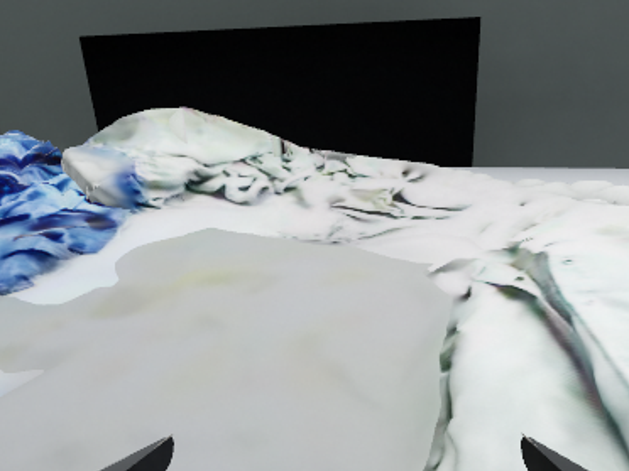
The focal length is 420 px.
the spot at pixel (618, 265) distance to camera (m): 0.434
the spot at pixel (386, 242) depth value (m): 0.815
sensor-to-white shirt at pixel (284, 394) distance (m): 0.392
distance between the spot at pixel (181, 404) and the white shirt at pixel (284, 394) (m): 0.091
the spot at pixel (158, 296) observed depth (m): 0.602
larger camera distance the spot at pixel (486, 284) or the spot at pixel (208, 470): spot at pixel (486, 284)
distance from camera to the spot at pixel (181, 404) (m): 0.395
